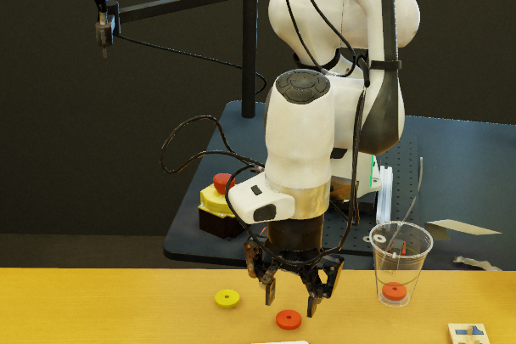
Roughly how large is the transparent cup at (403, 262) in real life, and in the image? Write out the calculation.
True size ~ 12.3 cm
Edges: (398, 220), (409, 301)
Size in the image = sqrt((409 - 398)**2 + (301 - 220)**2) = 82 px
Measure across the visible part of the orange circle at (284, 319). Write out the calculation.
True size ~ 3.8 cm
Edges: (276, 319), (301, 319)
Size in the image = 301 - 276 = 25 px
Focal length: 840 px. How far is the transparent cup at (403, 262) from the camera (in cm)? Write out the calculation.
Depth = focal length * true size / size in the image = 840 * 12.3 / 82 = 126.0 cm
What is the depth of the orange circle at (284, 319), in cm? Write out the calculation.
Depth = focal length * true size / size in the image = 840 * 3.8 / 25 = 127.7 cm
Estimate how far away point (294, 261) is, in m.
1.148
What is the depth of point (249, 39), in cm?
181.5
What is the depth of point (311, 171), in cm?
105.9
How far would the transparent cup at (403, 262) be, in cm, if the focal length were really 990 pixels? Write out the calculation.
Depth = focal length * true size / size in the image = 990 * 12.3 / 82 = 148.5 cm
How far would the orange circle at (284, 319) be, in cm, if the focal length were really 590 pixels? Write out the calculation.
Depth = focal length * true size / size in the image = 590 * 3.8 / 25 = 89.7 cm
